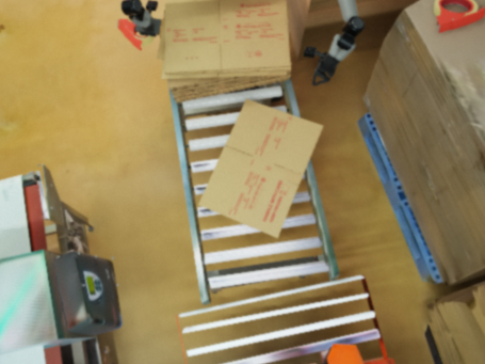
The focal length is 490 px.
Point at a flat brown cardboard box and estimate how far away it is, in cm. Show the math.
Location: (209, 49)
Edges: (165, 38), (287, 31)
Size in the image = √((287 - 165)² + (38 - 31)²) = 122 px
Actual size ≈ 53.0 cm
Distance = focal length · actual size / size in the image = 490 · 53.0 / 122 = 212.9 cm
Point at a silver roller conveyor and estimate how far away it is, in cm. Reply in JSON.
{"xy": [229, 275], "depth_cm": 201.3}
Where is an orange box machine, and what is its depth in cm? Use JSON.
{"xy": [348, 359], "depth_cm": 178.1}
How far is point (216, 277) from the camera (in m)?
2.020
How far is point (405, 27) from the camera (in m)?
2.061
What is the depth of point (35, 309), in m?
1.727
